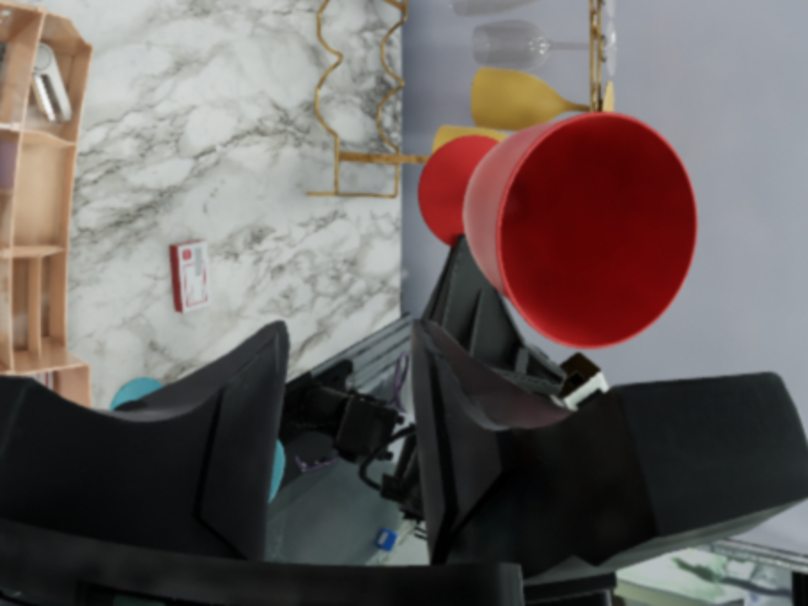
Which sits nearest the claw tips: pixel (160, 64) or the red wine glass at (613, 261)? red wine glass at (613, 261)
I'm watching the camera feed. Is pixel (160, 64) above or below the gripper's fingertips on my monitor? above
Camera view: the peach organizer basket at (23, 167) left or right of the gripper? left
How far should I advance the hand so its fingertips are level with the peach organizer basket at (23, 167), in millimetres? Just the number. 189
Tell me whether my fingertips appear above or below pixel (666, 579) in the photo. above
